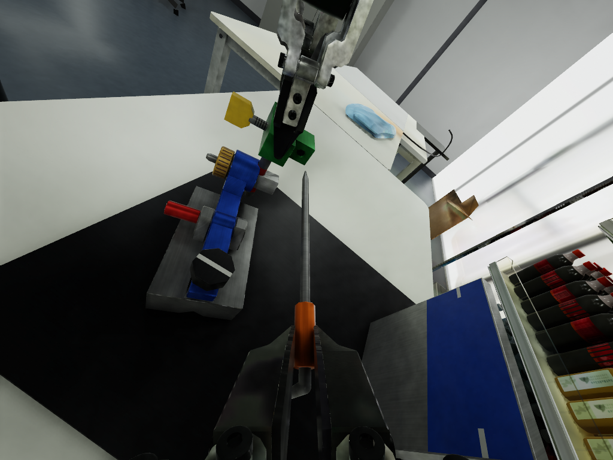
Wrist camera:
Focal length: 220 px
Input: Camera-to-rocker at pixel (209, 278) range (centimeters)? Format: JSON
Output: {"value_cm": 13.1}
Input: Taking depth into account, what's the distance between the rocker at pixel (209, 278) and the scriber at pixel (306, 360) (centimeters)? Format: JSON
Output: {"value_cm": 7.7}
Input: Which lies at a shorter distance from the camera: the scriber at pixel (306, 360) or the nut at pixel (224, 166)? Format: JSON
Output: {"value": "scriber"}
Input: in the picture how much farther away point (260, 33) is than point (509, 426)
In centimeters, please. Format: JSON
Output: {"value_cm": 77.8}
